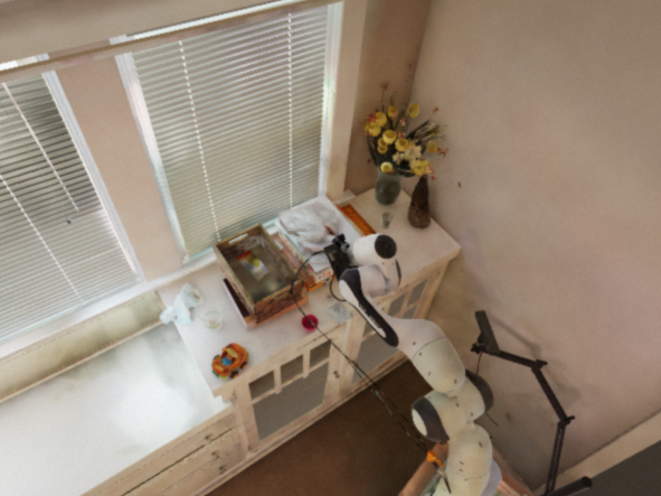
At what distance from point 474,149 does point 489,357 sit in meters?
0.988

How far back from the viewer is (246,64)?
130.9cm

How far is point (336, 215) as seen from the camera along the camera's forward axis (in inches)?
72.34

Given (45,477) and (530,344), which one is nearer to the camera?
(45,477)

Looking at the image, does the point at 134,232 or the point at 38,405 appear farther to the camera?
the point at 38,405

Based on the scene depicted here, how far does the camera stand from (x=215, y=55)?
4.072 feet

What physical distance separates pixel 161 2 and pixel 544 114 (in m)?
1.068

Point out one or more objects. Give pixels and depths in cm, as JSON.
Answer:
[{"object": "drawer", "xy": [177, 473], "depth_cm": 186.7}, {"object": "crumpled tissue", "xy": [180, 310], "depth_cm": 165.4}, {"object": "brown container", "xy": [257, 297], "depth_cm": 165.9}, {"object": "clear container", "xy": [206, 307], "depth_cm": 162.2}]

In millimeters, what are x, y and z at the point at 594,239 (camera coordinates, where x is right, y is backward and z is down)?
(794, -1412, -27)

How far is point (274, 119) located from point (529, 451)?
1874 mm

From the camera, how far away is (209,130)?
1390mm

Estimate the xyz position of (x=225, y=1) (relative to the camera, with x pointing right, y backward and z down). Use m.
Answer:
(-0.252, -1.131, -0.591)

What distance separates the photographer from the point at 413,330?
1202 millimetres

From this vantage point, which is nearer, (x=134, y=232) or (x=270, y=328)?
(x=134, y=232)

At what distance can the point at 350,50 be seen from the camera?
57.14 inches

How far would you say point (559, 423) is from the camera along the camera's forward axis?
5.460 ft

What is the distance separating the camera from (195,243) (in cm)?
169.7

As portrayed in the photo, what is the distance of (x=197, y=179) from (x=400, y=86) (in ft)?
2.721
